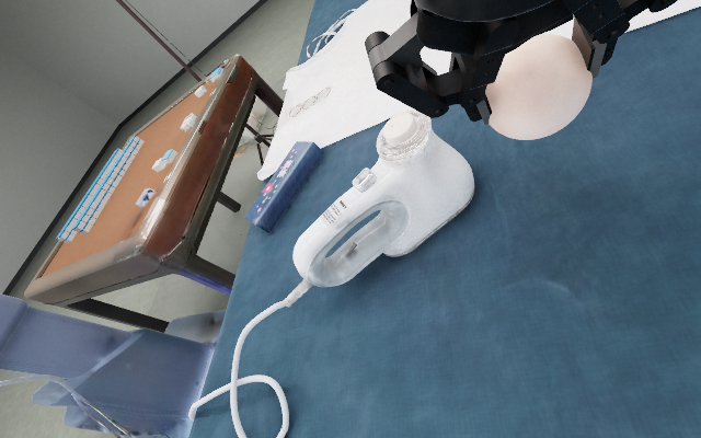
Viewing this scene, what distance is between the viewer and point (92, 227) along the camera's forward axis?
4.191 feet

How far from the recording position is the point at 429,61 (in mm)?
484

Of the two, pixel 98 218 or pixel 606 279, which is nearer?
pixel 606 279

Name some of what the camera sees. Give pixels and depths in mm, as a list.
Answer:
- blue floral box [283,182]: 497 mm
- white handheld steamer [420,183]: 291 mm
- white steamer power cord [245,332]: 315 mm

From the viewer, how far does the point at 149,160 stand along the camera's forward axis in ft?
4.278

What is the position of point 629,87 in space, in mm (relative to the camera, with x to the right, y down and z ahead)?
(254, -120, 291)

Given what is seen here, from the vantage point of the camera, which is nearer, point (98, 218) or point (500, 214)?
point (500, 214)

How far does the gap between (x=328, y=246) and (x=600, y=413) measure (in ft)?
0.730

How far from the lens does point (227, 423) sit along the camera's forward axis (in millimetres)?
357

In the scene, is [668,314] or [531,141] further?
[531,141]

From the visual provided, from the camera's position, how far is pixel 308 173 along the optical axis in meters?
0.515

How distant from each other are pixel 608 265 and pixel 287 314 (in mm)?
318

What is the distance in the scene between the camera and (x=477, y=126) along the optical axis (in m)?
0.370

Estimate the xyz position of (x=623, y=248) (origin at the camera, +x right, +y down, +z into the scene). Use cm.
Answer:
(19.9, 2.1, 23.3)

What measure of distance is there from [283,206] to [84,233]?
124.5cm

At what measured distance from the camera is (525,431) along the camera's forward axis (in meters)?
0.212

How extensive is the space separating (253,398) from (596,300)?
33.9 centimetres

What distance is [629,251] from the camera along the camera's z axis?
23.0 cm
